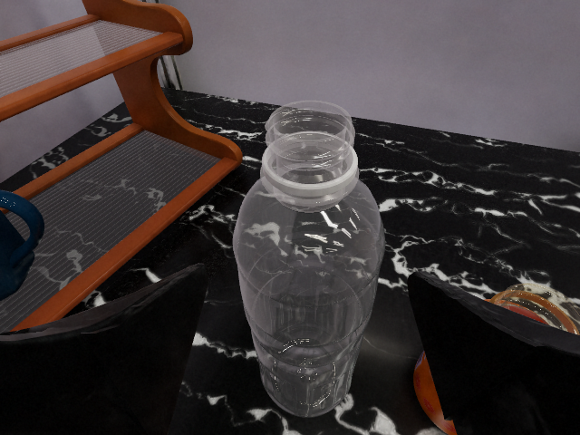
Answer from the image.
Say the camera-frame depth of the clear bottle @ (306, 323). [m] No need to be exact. 0.12
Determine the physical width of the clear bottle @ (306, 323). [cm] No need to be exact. 5
